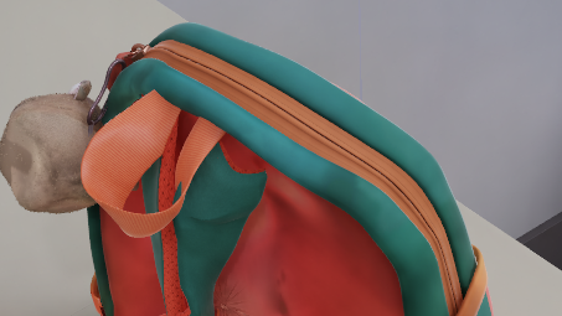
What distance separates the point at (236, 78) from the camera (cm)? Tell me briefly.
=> Roughly 101.9 centimetres.
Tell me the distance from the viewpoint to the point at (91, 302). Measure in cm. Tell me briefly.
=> Estimated at 126.5 centimetres.
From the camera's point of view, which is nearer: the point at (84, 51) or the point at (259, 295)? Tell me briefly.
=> The point at (259, 295) is closer.
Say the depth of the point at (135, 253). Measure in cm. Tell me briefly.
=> About 111.9 centimetres.
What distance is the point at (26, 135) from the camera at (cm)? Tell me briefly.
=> Its depth is about 108.2 centimetres.
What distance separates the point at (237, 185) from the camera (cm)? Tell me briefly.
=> 100.5 centimetres or so.
